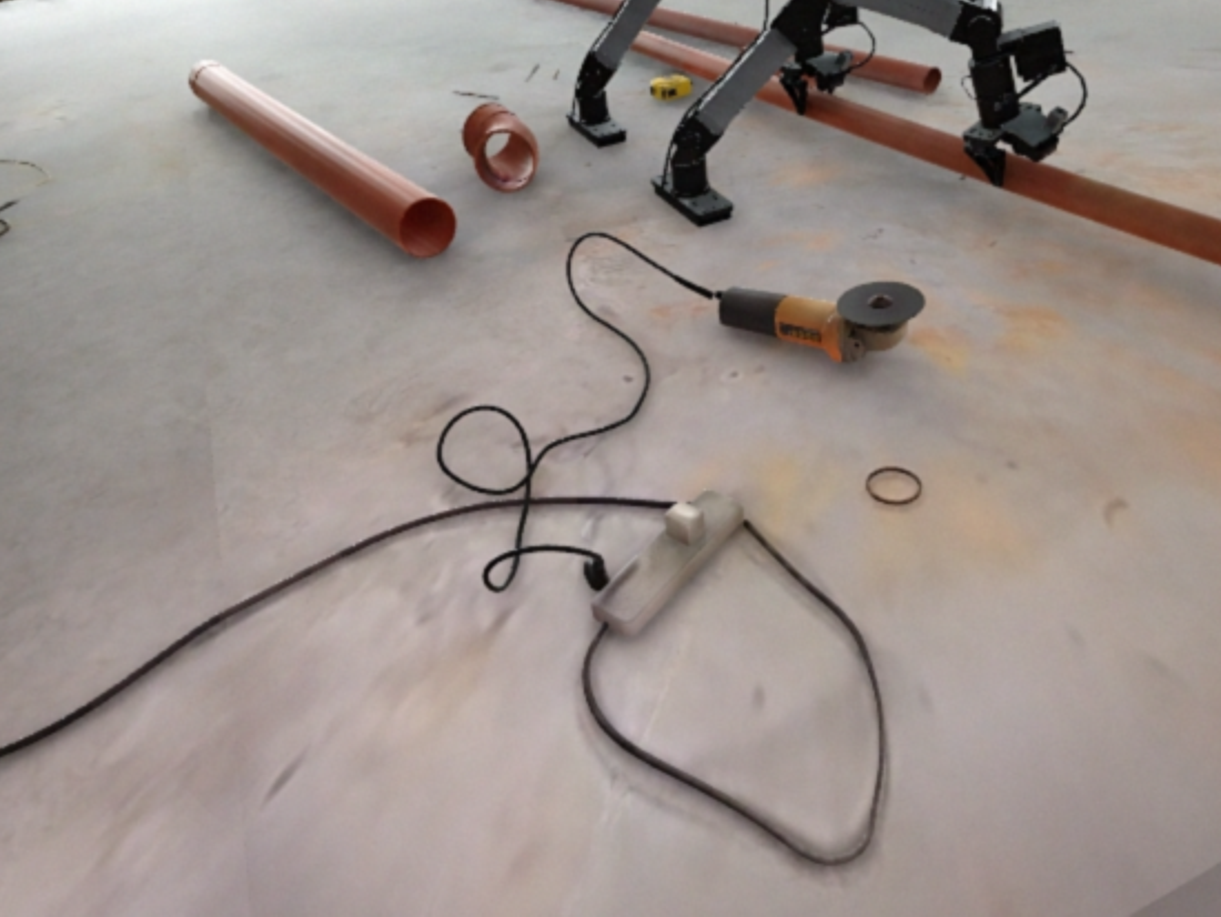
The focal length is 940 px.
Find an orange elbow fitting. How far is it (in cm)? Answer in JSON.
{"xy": [502, 172], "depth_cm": 187.5}
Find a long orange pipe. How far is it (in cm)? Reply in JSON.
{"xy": [1153, 216], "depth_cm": 126.2}
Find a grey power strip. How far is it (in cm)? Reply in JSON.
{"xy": [671, 567], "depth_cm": 92.6}
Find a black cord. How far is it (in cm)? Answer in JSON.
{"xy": [598, 582], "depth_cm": 92.9}
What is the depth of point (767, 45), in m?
1.439
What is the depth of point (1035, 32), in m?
1.317
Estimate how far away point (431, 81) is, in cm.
250.1
